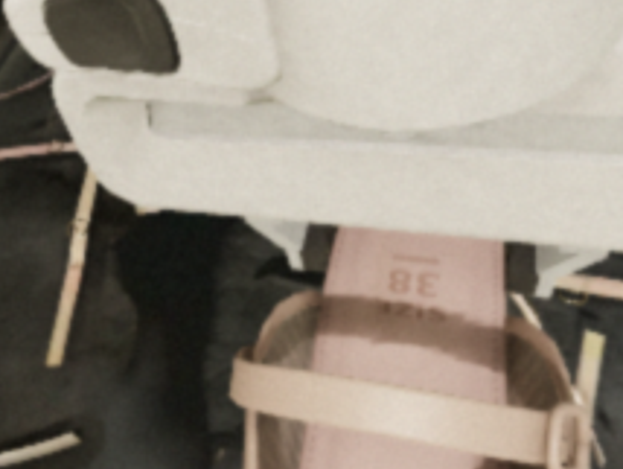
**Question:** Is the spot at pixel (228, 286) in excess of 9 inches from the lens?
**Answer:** Yep

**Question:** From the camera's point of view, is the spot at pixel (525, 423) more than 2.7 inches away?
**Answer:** Yep

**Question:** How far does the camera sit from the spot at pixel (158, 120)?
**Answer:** 6.9 inches

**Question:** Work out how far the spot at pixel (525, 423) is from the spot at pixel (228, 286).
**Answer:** 14.8 inches

